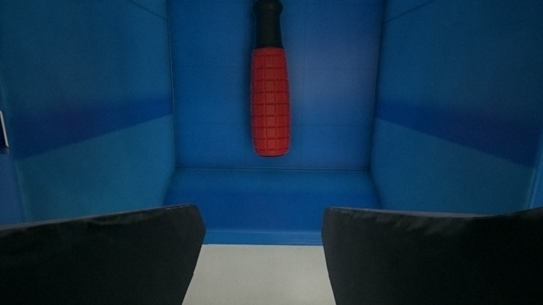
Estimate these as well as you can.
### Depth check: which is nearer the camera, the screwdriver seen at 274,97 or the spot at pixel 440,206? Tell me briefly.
Pretty sure it's the spot at pixel 440,206.

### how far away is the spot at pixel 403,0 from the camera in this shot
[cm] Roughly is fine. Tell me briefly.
About 15 centimetres from the camera.

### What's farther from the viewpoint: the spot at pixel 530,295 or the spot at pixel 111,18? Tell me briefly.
It's the spot at pixel 111,18.

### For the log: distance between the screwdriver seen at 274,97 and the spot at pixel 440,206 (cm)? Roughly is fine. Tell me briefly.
The distance is about 9 centimetres.

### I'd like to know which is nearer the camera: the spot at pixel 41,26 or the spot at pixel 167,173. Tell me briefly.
Going with the spot at pixel 41,26.

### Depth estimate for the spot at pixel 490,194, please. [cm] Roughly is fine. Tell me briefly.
The spot at pixel 490,194 sits about 9 centimetres away.

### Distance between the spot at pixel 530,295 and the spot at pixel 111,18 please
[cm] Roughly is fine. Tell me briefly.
approx 14 centimetres

